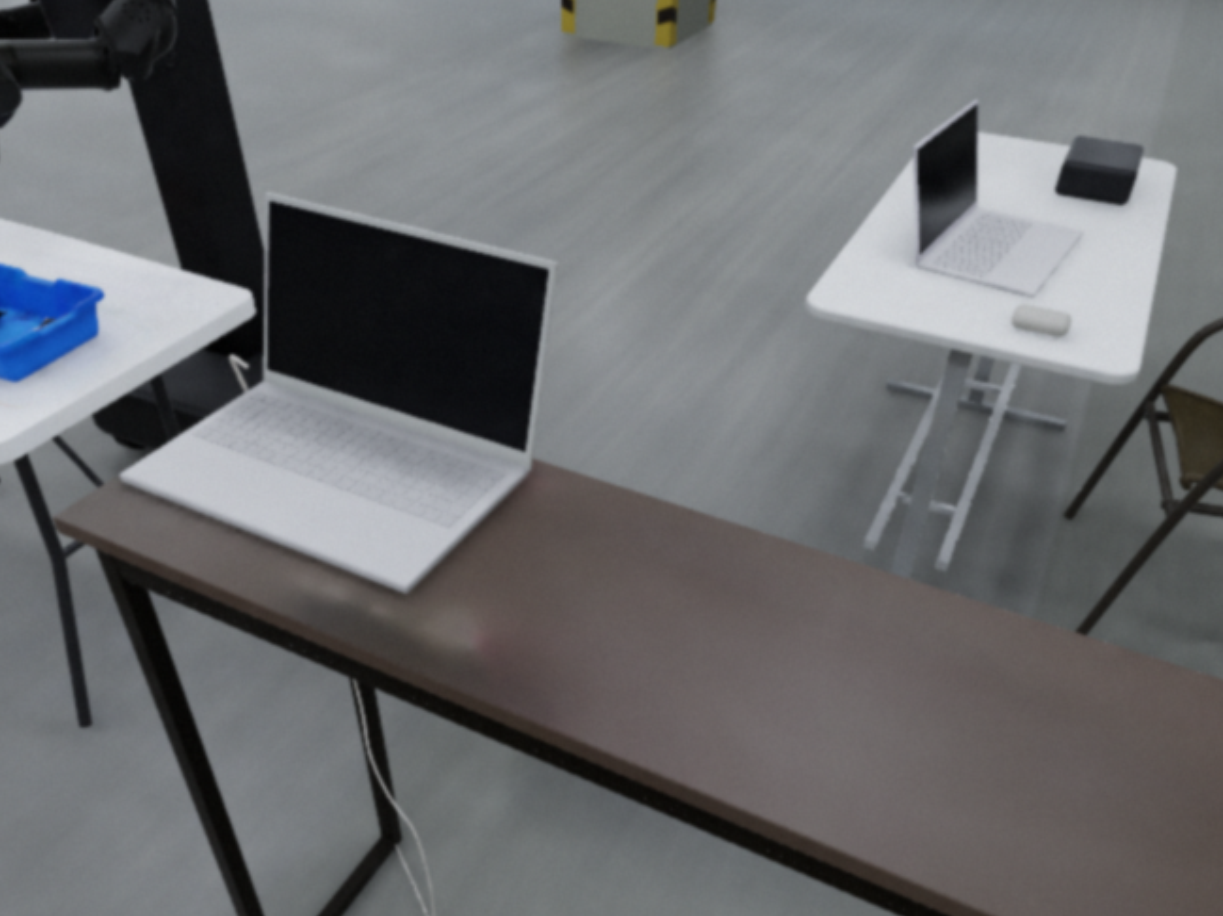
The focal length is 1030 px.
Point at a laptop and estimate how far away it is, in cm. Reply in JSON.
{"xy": [438, 383], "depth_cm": 114.5}
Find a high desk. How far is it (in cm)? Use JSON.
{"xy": [681, 658], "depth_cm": 92.5}
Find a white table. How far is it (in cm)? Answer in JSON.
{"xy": [926, 311], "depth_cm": 193.9}
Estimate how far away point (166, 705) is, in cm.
122.3
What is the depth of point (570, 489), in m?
1.12
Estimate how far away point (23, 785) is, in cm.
199.3
